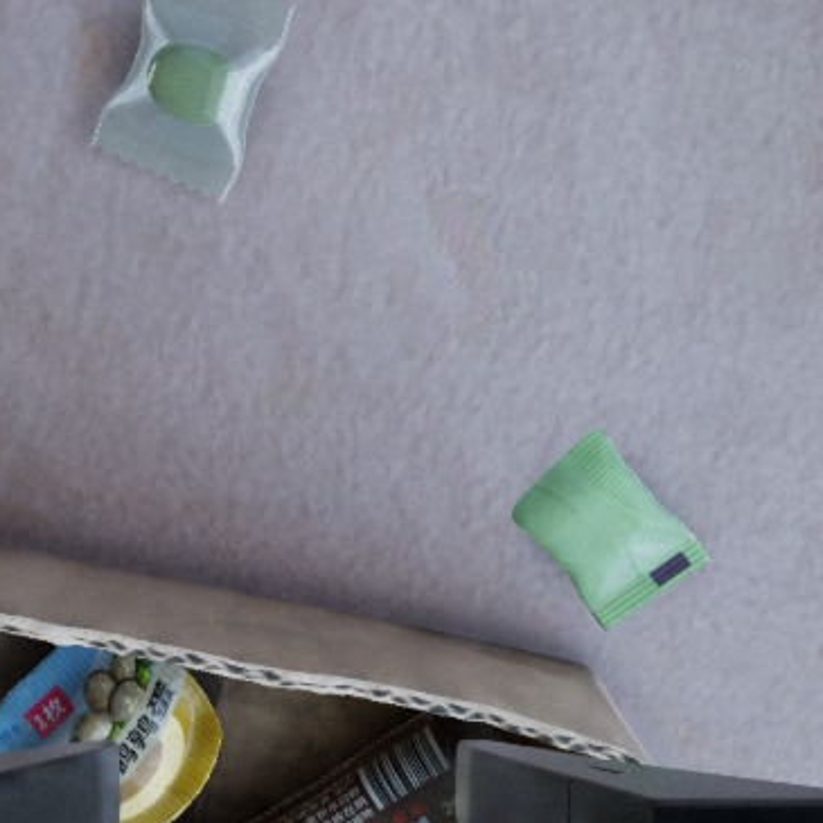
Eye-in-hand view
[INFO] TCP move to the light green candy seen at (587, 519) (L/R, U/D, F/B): 0.06 m right, 0.01 m up, 0.11 m forward
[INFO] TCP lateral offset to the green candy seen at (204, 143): 0.02 m left
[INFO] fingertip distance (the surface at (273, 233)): 0.12 m
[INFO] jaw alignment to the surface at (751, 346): 0.09 m right, 0.04 m up
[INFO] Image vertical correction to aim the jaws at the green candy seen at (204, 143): up
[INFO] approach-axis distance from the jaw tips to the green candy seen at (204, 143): 0.09 m
